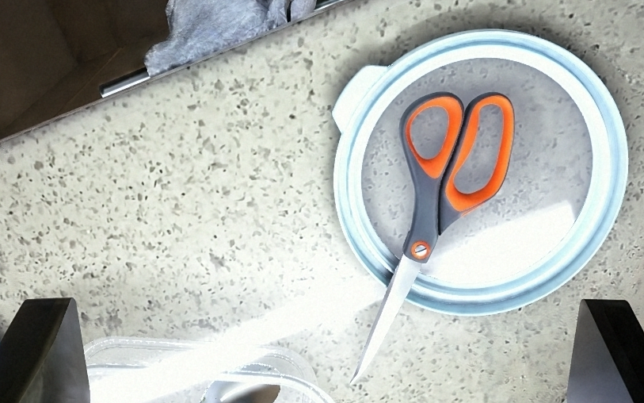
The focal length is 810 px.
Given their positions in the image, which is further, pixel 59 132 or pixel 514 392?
pixel 514 392

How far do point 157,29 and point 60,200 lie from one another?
0.861 meters

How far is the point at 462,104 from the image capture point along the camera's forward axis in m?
0.499

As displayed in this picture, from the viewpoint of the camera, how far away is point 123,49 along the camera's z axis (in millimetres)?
1169

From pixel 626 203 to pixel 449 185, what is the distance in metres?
0.129

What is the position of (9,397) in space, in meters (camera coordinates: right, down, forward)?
(-0.040, 0.025, 0.106)

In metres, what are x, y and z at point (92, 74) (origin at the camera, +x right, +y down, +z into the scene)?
(-0.289, -0.160, 1.032)

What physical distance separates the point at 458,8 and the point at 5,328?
35.9 centimetres

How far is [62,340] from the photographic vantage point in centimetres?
12.0

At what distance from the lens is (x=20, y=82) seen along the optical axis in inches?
38.17

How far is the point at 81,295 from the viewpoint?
1.770 ft

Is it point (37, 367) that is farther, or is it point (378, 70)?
point (378, 70)

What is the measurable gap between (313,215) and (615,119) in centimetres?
20.1

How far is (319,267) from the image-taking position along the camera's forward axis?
0.545 metres

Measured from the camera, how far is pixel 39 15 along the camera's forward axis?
113.5 cm

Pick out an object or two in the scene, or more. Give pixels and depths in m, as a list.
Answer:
- spoon (223, 395): 0.563 m

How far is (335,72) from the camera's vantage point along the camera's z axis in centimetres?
50.2

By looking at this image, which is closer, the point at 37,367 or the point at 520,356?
the point at 37,367
